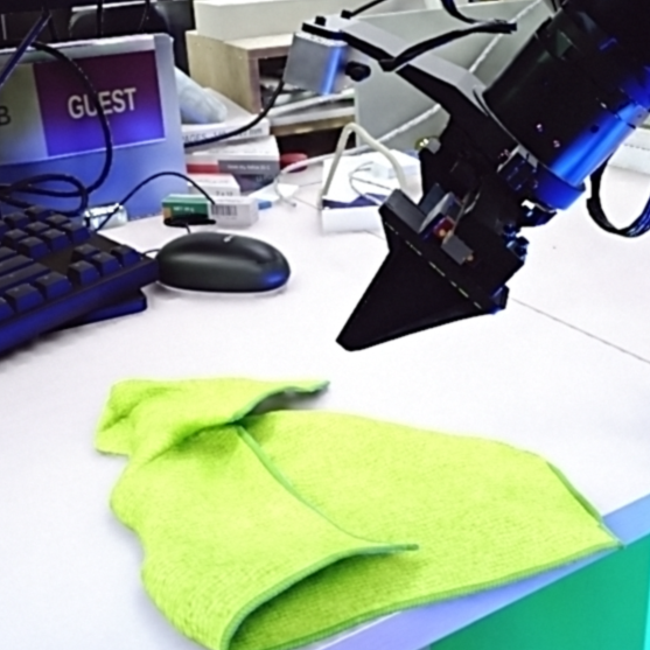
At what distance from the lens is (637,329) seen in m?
0.62

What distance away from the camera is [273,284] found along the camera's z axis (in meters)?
0.71

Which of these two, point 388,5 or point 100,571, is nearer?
point 100,571

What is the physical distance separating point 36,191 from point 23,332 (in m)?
0.21

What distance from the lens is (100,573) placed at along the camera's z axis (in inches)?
16.81

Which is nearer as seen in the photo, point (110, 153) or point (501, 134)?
point (501, 134)

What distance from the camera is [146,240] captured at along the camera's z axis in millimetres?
846

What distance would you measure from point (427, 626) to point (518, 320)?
0.29 meters

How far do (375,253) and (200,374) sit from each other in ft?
0.78

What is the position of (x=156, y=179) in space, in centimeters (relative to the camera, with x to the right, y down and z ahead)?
(-15.7, -13.7, 90.1)

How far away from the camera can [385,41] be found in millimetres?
393

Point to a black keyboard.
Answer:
(40,264)

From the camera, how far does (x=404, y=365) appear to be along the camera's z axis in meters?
0.59

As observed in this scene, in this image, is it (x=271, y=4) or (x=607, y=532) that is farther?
(x=271, y=4)

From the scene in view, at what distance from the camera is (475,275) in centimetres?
35.7

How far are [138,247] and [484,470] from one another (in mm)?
456

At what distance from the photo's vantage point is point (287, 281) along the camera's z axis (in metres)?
0.72

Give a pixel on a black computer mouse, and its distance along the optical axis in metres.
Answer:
(258, 266), 0.705 metres

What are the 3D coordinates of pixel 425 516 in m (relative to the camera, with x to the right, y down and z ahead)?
(0.046, 0.088, 0.440)

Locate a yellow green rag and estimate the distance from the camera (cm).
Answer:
[256, 556], 39.7 cm

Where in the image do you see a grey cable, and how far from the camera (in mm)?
(368, 139), 751 mm
